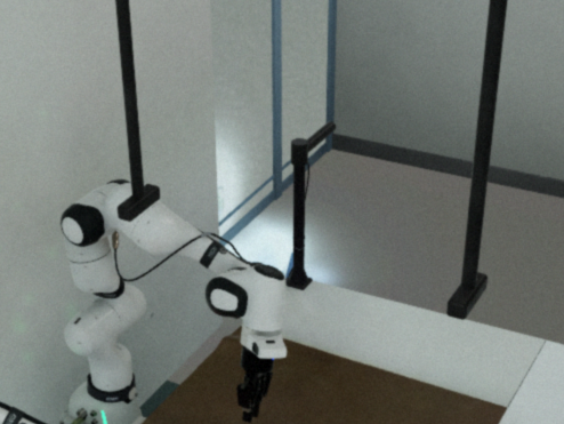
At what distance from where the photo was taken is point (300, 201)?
3.170 m

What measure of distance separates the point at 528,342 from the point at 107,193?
1.275 metres

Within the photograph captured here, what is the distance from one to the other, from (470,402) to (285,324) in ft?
1.944

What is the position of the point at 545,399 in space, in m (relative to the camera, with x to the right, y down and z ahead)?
(0.678, 0.485, 2.846)

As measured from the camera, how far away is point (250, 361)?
7.837ft

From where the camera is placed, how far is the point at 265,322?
2.362m

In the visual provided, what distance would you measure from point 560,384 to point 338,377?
1.892 feet

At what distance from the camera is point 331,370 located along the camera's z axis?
2938 millimetres

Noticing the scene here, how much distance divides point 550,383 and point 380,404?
1.507 ft

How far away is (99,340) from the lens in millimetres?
2666

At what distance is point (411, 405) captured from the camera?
2.819 meters

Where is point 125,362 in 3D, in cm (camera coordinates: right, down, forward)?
(-40.7, 39.2, 278.1)

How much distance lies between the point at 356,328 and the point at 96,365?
784 millimetres

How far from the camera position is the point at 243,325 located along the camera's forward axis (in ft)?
7.835

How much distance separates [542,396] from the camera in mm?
2858

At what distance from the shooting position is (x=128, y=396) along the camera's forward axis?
2.830 m

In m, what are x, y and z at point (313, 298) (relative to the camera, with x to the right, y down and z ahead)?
(0.093, 0.261, 3.254)
